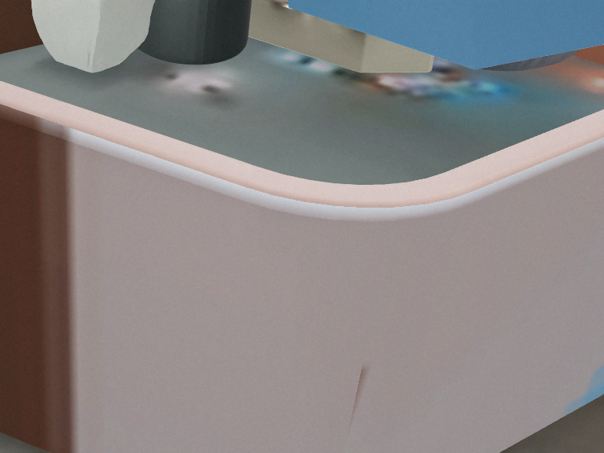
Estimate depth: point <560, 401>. approximately 92.8 cm
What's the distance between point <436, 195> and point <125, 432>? approximately 18.9 cm
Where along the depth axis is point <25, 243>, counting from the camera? approximately 81.2 cm
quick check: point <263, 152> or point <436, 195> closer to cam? point <436, 195>
